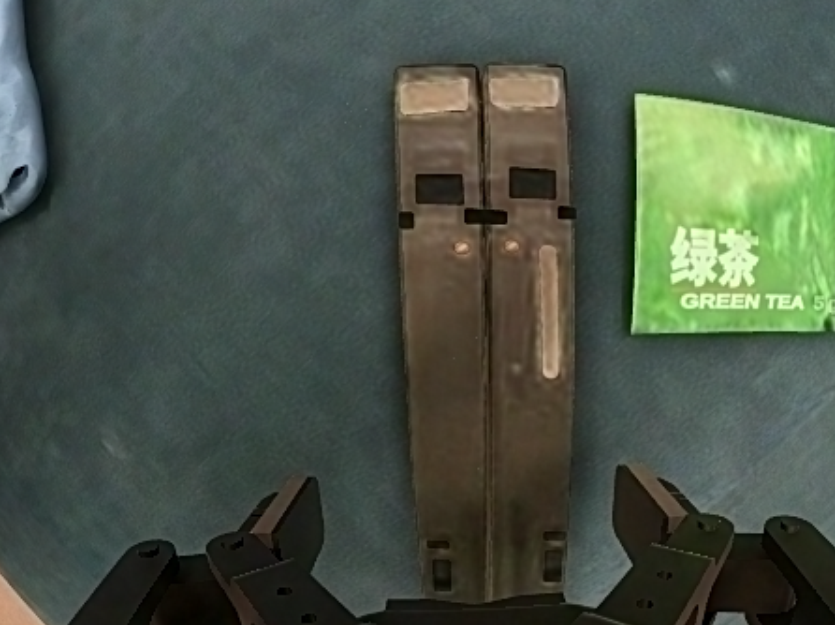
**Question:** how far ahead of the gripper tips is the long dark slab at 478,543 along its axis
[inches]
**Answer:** Around 1.3 in to go.

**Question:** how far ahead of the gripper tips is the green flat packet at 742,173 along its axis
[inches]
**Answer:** Around 1.3 in to go.

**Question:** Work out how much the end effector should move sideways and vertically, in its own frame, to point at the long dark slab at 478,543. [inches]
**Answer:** Go 0.2 in to the right and 1.4 in down.

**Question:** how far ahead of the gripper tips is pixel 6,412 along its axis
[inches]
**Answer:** Around 1.9 in to go.

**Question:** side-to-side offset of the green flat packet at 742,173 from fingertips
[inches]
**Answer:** It's 4.0 in to the right.

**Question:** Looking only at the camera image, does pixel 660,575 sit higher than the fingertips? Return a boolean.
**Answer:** False.

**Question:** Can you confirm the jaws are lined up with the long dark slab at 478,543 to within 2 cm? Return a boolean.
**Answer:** False

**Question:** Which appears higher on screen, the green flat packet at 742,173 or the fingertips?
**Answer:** In the image, the green flat packet at 742,173 appears higher than the fingertips.

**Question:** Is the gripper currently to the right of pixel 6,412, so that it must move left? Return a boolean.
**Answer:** True

